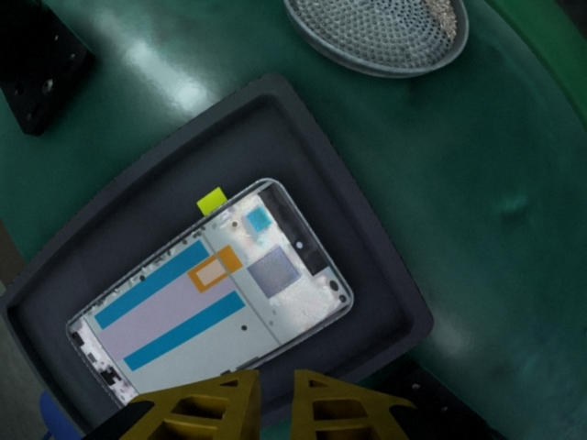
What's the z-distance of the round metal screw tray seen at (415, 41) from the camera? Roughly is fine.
0.14 m

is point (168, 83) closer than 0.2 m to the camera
yes

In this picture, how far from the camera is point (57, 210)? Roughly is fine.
0.14 m

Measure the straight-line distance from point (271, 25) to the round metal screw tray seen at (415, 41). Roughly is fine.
0.09 m

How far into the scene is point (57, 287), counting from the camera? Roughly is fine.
0.14 m

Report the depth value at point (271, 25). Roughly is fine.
0.14 m

